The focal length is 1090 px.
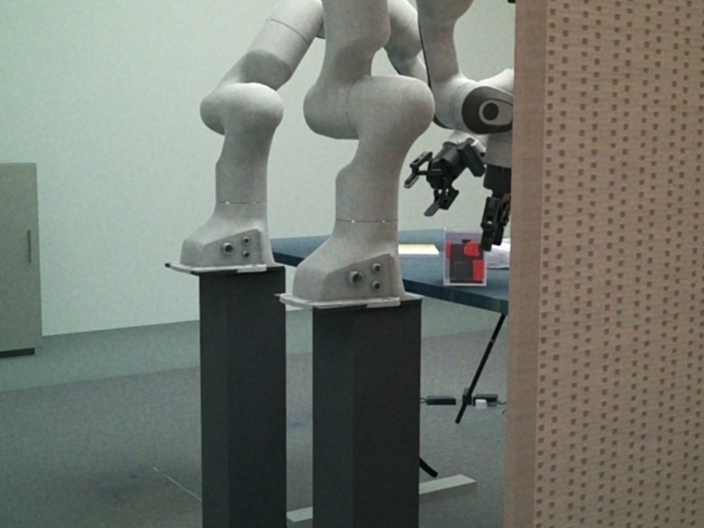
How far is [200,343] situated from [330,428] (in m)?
0.56

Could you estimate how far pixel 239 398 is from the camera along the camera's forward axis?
7.555ft

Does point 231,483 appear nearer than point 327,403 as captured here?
No

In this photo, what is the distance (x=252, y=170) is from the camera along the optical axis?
227.0 centimetres

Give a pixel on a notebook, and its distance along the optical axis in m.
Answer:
(432, 249), 2.579 m

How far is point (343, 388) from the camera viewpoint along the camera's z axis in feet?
6.16

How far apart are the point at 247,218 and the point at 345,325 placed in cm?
51.2

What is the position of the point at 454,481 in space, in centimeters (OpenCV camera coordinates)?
(28.6, 61.0, 305.3)

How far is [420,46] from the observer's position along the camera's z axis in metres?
2.48

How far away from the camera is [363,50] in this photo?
1.82m

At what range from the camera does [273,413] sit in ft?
7.71

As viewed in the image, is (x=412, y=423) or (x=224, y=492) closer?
(x=412, y=423)

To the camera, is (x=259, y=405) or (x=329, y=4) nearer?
(x=329, y=4)

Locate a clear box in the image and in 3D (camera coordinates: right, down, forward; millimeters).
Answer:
(457,251), at (200, -23, 2071)

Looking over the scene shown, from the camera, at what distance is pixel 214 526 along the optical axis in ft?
7.84

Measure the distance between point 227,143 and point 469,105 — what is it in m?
0.55

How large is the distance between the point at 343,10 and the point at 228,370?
2.778ft

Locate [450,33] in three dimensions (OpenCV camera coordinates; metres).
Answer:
(0.183, -0.429, 2.025)

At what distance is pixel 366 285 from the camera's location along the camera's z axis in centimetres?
185.0
